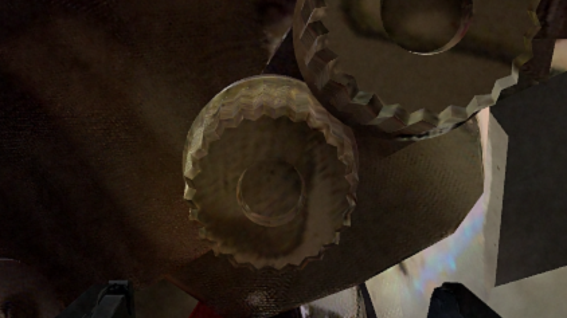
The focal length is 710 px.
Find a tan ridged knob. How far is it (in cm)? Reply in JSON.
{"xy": [280, 165], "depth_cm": 10.4}
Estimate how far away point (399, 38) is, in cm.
8.0
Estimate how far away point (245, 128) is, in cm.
10.0
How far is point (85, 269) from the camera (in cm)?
22.5
